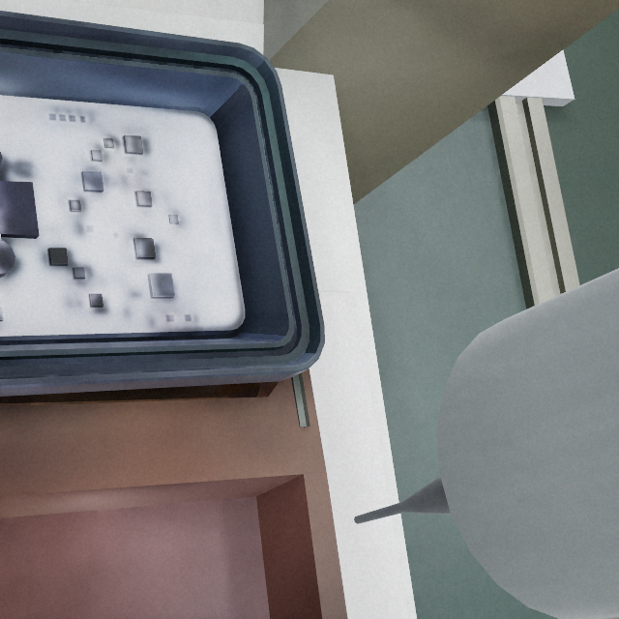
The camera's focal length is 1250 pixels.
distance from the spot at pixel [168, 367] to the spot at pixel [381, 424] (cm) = 17.7
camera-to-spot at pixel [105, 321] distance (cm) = 35.4
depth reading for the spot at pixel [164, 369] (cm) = 34.6
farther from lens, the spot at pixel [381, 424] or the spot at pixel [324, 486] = spot at pixel [381, 424]
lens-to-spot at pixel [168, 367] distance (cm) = 34.7
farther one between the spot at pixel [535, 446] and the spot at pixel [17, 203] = spot at pixel [17, 203]
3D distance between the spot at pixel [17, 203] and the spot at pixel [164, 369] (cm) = 6.2
